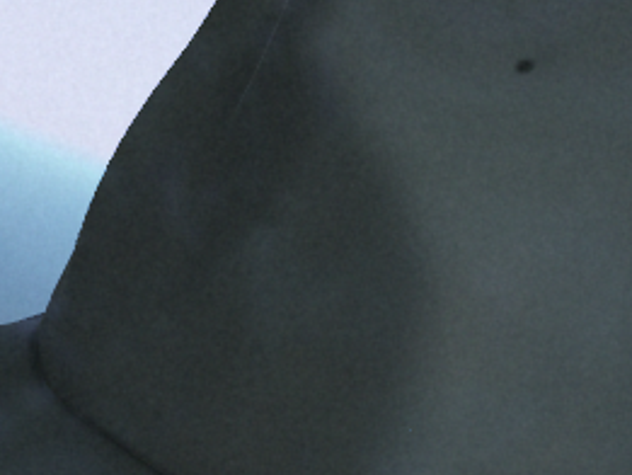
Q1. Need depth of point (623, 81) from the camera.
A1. 743 millimetres

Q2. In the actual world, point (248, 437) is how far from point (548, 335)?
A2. 49 millimetres

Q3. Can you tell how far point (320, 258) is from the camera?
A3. 749 millimetres

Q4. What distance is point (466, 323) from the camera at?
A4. 736 millimetres

